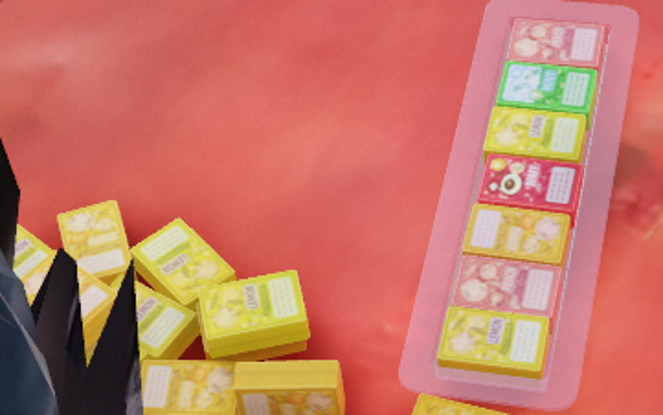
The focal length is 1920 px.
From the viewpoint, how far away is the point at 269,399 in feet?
1.507

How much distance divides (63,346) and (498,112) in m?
0.148

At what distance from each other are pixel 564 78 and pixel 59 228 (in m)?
0.142

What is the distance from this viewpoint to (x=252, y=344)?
0.471 metres

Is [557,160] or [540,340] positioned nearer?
[540,340]

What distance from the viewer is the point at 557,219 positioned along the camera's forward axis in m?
0.491

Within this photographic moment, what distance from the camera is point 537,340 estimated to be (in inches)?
18.38

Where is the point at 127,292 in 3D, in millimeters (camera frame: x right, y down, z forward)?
(-42, 18, 396)

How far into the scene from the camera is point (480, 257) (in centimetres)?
48.5

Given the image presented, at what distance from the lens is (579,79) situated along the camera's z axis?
0.521m

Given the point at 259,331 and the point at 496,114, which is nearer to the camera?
the point at 259,331

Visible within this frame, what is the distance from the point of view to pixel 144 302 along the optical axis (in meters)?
0.486

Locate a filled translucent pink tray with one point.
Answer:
[522,78]

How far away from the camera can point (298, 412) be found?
463 mm

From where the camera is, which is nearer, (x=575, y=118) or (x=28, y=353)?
(x=28, y=353)

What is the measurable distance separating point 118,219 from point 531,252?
10.8cm

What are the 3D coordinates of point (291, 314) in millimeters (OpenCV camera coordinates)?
(-10, 26, 468)

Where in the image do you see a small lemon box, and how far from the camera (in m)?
[263,322], 0.468 m
